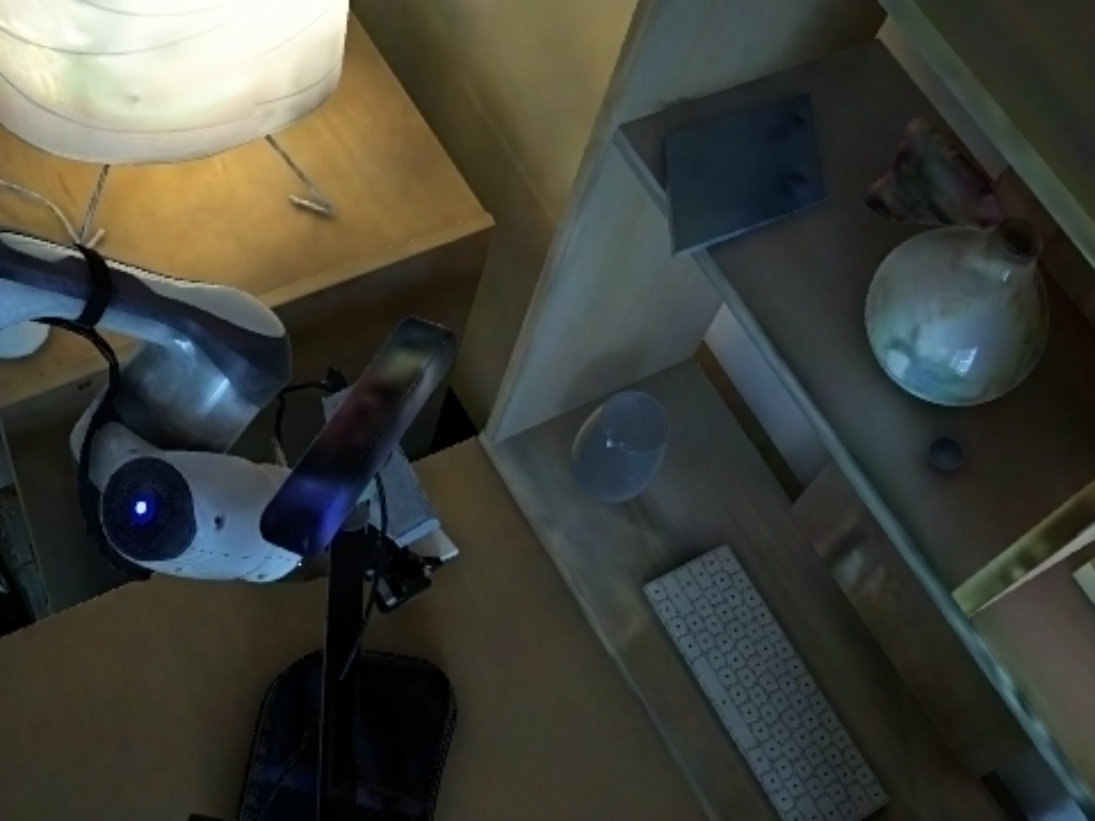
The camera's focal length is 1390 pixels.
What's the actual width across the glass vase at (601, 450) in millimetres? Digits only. 108
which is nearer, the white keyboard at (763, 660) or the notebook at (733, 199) notebook
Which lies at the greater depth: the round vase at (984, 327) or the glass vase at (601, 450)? glass vase
